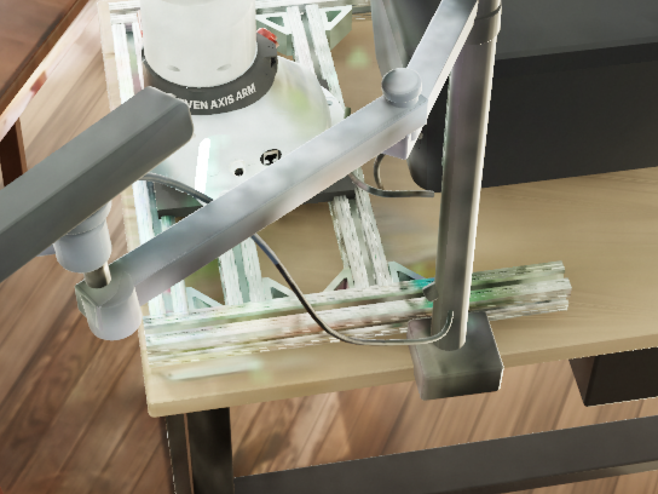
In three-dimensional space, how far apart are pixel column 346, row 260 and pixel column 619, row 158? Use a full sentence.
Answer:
Going straight from pixel column 346, row 260 to pixel column 619, row 158 covers 1.0 ft.
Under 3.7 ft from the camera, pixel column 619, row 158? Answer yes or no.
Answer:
No.
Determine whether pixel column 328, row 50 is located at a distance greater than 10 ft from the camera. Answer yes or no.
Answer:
No.
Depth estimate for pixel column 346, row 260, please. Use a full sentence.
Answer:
Pixel column 346, row 260 lies at roughly 5.3 ft from the camera.
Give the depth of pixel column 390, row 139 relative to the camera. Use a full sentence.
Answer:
Measured from the camera, pixel column 390, row 139 is 3.6 ft away.
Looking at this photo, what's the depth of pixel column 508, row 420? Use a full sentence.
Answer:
From where the picture was taken, pixel column 508, row 420 is about 8.0 ft away.
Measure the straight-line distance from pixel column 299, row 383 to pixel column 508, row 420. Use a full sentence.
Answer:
The vector from pixel column 299, row 383 to pixel column 508, row 420 has a length of 3.2 ft.
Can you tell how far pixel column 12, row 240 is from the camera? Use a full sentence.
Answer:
In camera coordinates, pixel column 12, row 240 has a depth of 2.9 ft.
